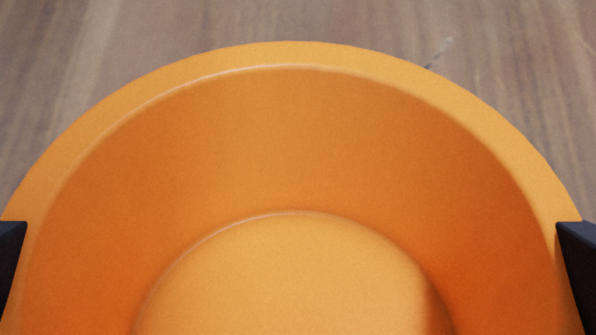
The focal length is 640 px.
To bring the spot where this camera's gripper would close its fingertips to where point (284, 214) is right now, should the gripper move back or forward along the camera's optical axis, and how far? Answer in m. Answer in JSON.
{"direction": "forward", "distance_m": 0.022}

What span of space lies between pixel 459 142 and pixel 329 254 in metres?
0.031

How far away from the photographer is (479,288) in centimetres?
8.2

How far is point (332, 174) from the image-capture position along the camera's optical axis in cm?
9.3

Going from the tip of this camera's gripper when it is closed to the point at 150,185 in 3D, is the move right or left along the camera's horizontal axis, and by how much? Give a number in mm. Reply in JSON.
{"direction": "left", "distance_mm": 18}

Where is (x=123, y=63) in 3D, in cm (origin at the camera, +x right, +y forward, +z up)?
(-6.2, 23.0, 3.7)

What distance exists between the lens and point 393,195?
9.1cm

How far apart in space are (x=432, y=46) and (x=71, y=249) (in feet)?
0.610

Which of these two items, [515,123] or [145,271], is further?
[515,123]

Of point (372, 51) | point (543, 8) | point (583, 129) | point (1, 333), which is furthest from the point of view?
point (543, 8)

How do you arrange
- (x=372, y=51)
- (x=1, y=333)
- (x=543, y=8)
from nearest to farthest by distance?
(x=1, y=333), (x=372, y=51), (x=543, y=8)

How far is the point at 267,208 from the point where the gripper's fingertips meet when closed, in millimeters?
22

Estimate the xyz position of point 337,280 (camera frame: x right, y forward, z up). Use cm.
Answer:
(0.6, 9.5, -1.7)

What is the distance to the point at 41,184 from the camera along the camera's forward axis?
0.225ft

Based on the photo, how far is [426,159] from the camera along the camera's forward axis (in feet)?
0.268

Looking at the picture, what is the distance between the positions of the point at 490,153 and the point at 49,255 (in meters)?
0.049

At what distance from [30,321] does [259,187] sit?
41mm

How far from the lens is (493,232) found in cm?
7.6

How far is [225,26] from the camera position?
0.241 metres

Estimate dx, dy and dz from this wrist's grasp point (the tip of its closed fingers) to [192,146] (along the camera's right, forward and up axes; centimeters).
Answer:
(-1.3, 0.5, 1.3)

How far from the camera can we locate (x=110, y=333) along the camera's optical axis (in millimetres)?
84

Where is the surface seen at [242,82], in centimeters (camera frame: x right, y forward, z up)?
(-0.7, 7.9, 1.1)

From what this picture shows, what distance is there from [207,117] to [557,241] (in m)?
0.044

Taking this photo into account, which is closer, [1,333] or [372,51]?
[1,333]

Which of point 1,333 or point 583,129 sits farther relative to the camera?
point 583,129

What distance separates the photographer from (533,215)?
0.220ft
